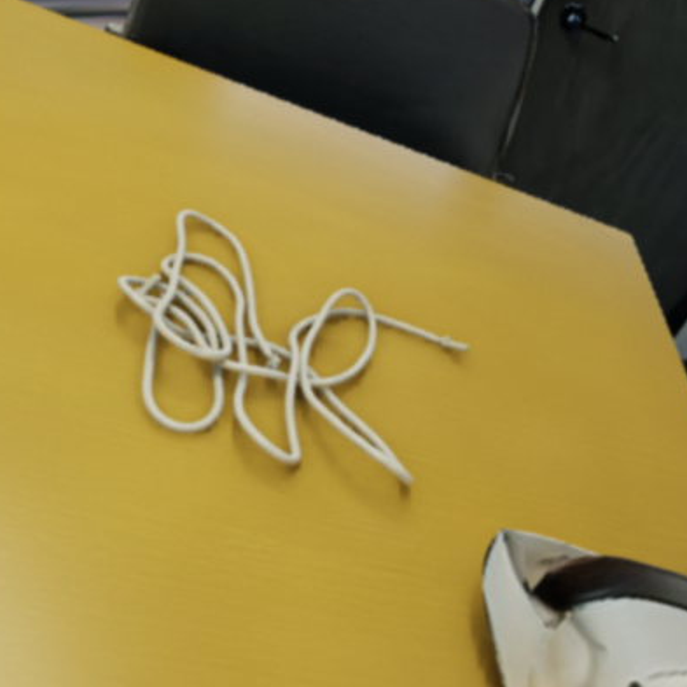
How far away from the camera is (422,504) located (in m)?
0.516

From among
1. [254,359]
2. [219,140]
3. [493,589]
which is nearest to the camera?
[493,589]

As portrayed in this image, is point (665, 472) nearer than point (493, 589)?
No

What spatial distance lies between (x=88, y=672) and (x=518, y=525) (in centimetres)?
29.0

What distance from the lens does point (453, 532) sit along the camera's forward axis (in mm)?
505

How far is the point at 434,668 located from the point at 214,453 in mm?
185

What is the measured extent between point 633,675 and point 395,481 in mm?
219

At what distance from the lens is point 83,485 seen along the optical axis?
0.446 meters

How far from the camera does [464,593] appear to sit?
0.469m

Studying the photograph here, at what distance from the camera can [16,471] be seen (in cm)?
43.9

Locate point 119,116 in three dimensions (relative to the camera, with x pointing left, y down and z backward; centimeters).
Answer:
(22.0, -22.5, -79.7)

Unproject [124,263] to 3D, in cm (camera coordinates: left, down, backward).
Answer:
(16.7, -6.1, -61.5)

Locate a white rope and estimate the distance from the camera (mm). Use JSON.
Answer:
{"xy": [180, 280], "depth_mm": 592}

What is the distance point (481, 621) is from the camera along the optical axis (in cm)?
45.6

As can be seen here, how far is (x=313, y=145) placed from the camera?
89.7 cm

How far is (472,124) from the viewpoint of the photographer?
101.8 centimetres

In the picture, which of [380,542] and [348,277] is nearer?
[380,542]

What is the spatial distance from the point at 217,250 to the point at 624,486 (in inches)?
15.19
